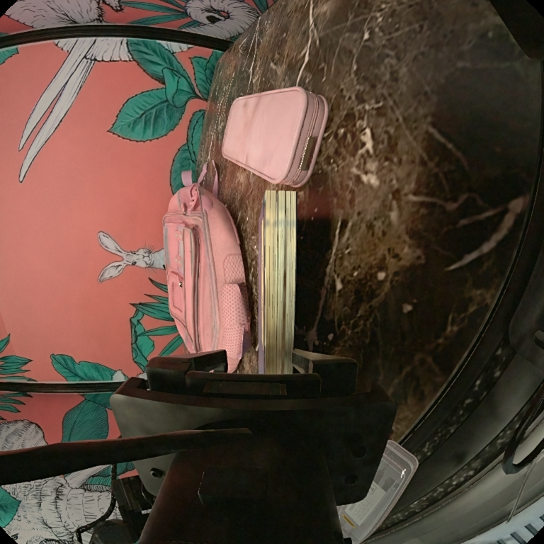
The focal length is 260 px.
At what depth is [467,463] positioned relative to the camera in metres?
0.08

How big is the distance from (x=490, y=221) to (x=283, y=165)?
15.5 centimetres

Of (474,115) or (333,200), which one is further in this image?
(333,200)

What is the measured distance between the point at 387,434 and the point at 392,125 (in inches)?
6.43

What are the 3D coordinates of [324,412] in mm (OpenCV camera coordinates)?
(17, 44, 71)

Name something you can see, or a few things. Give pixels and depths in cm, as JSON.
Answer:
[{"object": "pink pencil case", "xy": [278, 133], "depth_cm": 19.9}, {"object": "pink backpack", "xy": [207, 249], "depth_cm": 32.4}]

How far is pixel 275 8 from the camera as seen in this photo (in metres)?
0.24

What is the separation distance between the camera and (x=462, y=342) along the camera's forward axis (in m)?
0.10

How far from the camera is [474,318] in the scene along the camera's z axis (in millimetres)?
94

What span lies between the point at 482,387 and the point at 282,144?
21.6 cm

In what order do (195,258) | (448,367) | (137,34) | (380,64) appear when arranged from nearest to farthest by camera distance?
(448,367) < (380,64) < (195,258) < (137,34)

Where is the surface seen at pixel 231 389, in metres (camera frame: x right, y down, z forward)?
(-0.014, 0.041, 0.082)

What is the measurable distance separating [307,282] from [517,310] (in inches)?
6.45

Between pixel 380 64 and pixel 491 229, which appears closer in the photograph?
pixel 491 229

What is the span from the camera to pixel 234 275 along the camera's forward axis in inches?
12.41

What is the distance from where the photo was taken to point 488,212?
0.09 m

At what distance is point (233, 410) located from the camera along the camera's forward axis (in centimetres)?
7.1

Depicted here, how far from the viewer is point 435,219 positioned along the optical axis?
0.11 metres
